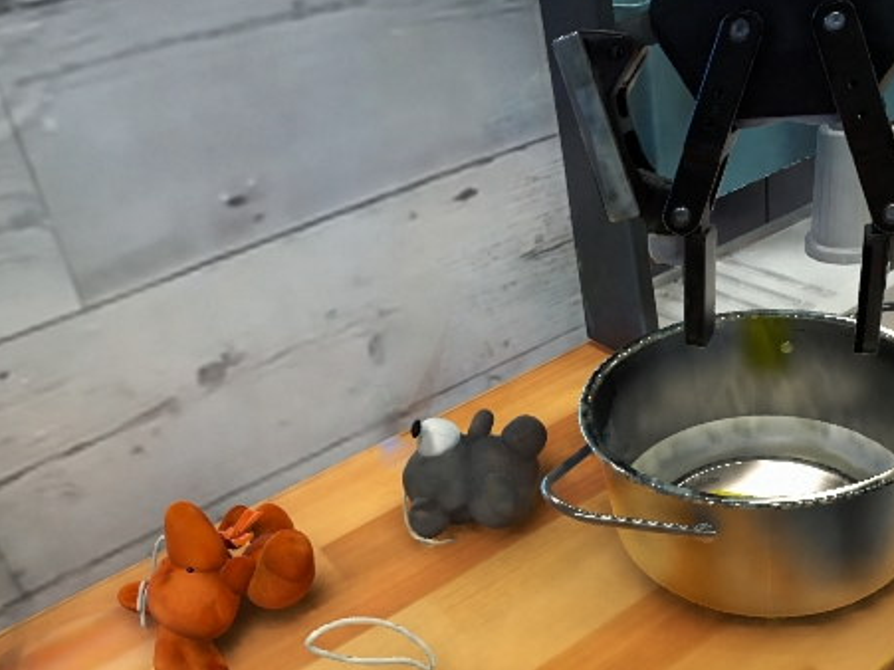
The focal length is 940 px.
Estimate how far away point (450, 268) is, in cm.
46.0
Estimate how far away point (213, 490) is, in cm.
42.9
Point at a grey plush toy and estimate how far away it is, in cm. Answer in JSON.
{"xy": [478, 462], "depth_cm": 39.2}
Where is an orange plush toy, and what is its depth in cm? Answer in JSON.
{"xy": [201, 591], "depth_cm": 34.8}
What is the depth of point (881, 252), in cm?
28.0
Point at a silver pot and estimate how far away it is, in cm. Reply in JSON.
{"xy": [744, 413], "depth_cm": 40.7}
